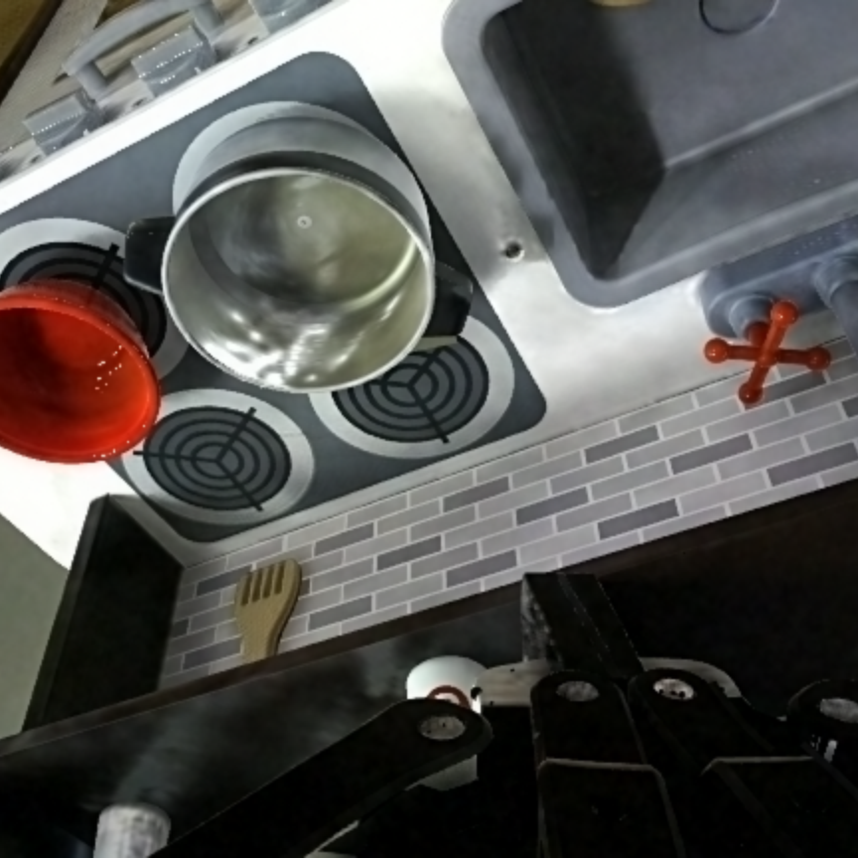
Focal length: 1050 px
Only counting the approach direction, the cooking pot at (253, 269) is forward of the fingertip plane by 38.7 cm.
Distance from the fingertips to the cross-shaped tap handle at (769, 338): 36.5 cm.
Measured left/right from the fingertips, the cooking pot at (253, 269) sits 8.4 cm to the left.
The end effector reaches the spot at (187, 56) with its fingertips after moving 11.3 cm to the left, 12.4 cm up and 38.8 cm forward.
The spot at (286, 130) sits 34.1 cm from the gripper's fingertips.
